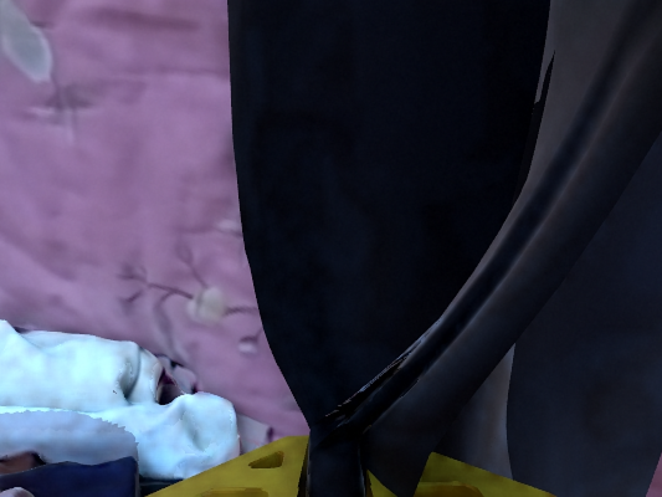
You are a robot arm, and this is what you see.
Query: i need the depth for the point at [194, 363]
Result: ~11.3 in.
Query: So how far away from us is the point at [47, 322] in this picture?
Result: ~12.4 in.
Query: Let me know the depth of the point at [411, 0].
Result: ~6.6 in.
